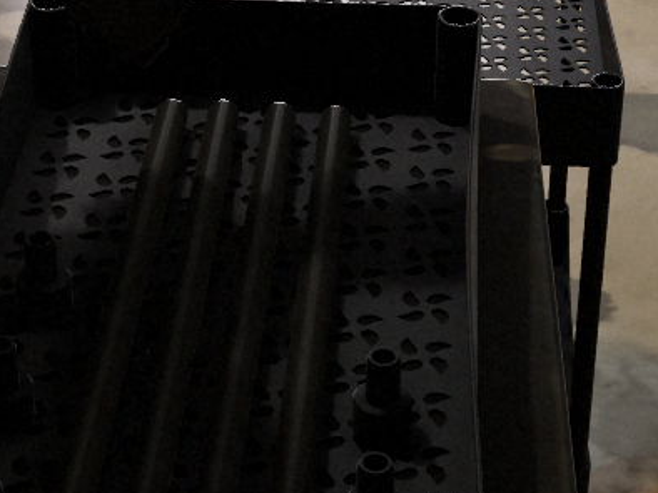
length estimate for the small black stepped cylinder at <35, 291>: 0.03 m
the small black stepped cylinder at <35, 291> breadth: 0.02 m
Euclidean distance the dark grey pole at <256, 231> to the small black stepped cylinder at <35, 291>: 0.09 m
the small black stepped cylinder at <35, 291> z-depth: 0.71 m
